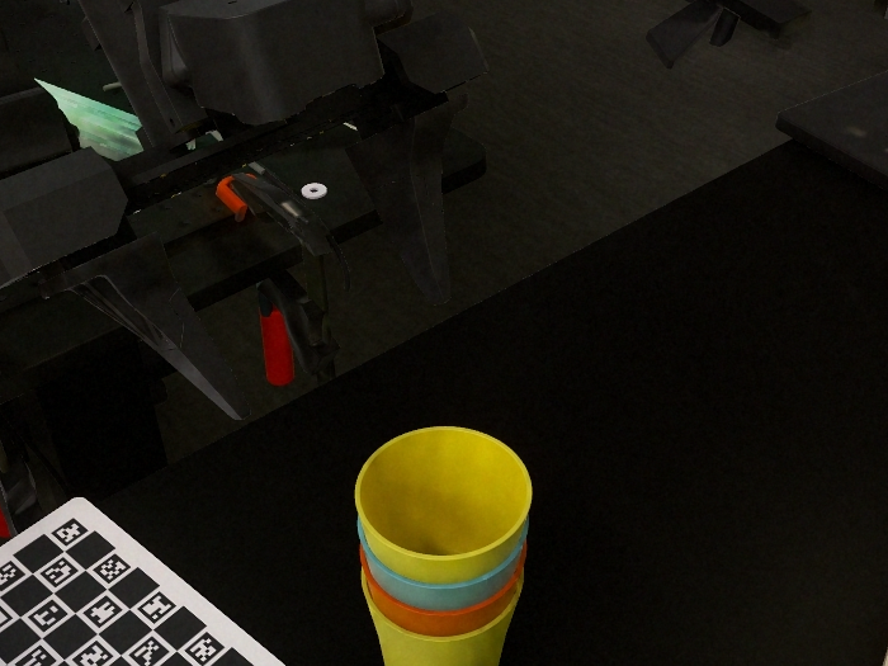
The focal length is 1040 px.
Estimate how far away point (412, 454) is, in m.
0.50
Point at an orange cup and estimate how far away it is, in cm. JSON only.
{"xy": [468, 620], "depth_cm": 46.9}
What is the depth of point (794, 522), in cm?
64.1
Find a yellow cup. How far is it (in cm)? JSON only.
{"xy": [424, 509], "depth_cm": 51.8}
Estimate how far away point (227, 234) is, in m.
0.71
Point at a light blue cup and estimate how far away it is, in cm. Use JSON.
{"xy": [415, 591], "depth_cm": 45.4}
